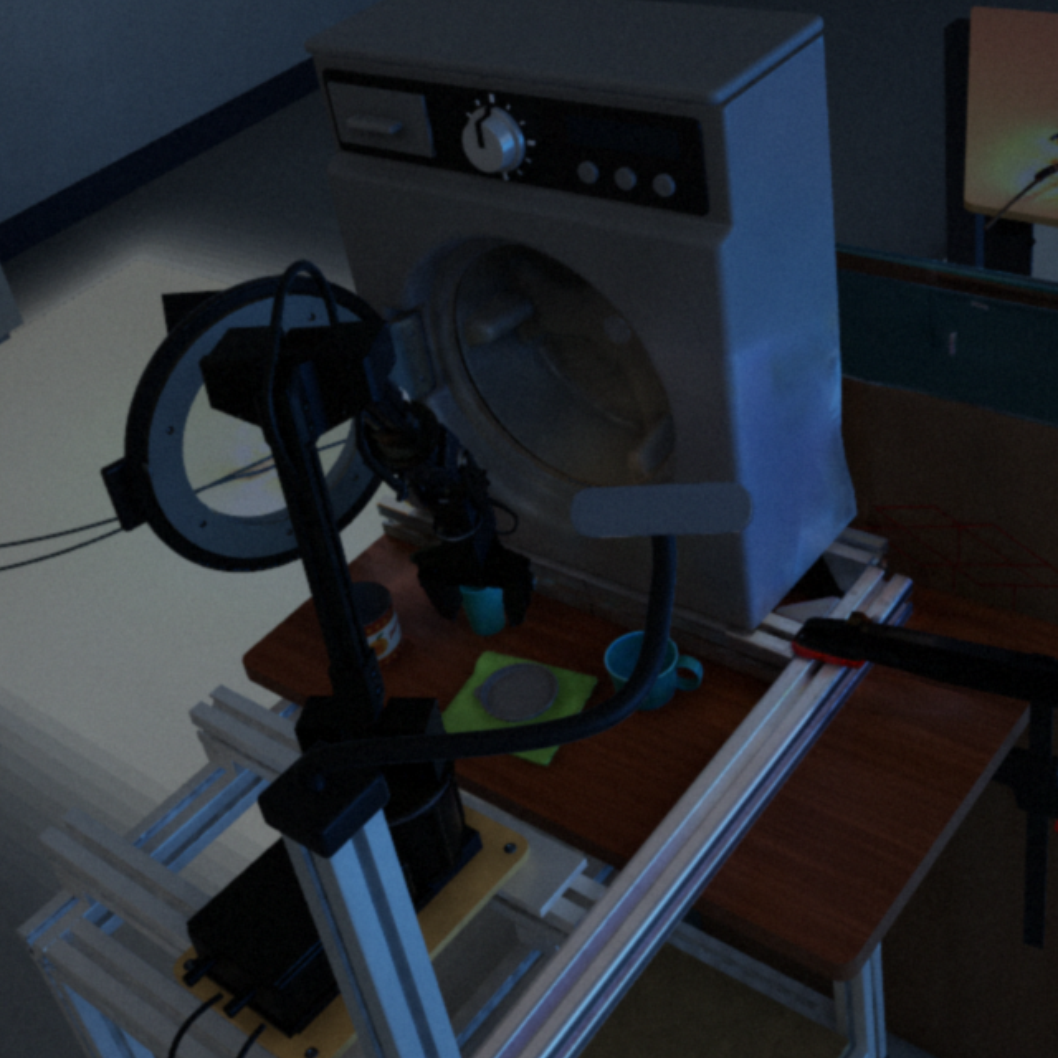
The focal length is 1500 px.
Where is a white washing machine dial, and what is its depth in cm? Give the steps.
Position in the image: (490, 141)
Opposite edges: (469, 118), (517, 166)
Apparent size = √((517 − 469)² + (166 − 118)²) = 68 px
Real size ≈ 4.8 cm
Depth = focal length × real size ÷ apparent size = 1500 × 4.8 ÷ 68 = 105.9 cm
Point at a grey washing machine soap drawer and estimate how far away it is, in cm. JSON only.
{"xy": [362, 104], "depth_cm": 116.1}
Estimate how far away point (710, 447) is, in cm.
110.1
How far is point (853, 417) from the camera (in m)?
1.259
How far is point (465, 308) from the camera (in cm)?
128.3
